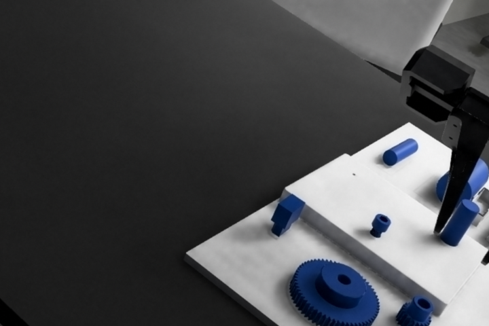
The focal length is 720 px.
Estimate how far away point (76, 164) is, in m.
0.51
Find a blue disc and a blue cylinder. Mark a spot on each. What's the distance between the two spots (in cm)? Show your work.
Blue disc: pixel (322, 282), depth: about 47.2 cm
Blue cylinder: pixel (466, 206), depth: about 56.2 cm
Offset across the image: about 12.6 cm
Depth offset = 56.2 - 47.2 = 9.0 cm
Total distance = sqrt(offset across the image^2 + depth offset^2) = sqrt(12.6^2 + 9.0^2) = 15.5 cm
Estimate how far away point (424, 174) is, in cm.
69.4
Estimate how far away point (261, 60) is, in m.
0.78
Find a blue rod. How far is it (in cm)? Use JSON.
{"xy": [408, 147], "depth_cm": 69.3}
